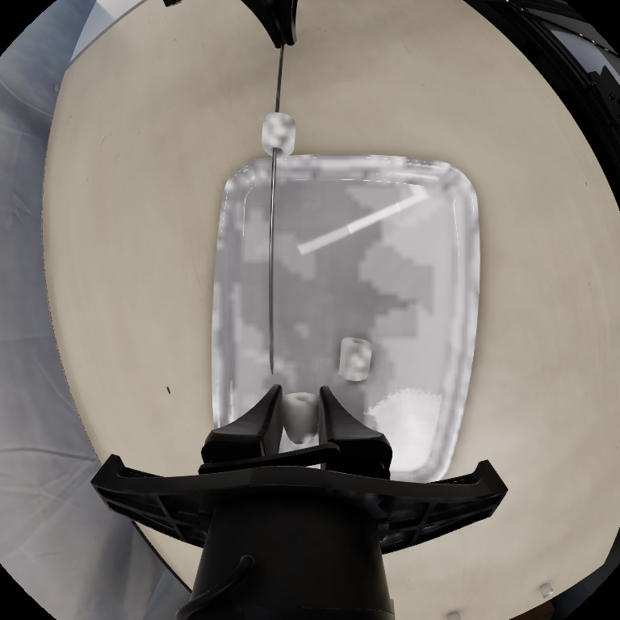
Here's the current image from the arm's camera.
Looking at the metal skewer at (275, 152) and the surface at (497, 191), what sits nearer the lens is the metal skewer at (275, 152).
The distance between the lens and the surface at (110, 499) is 72 mm.
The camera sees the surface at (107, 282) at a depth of 241 mm.
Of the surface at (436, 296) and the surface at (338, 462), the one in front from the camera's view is the surface at (338, 462).
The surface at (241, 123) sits 207 mm from the camera.
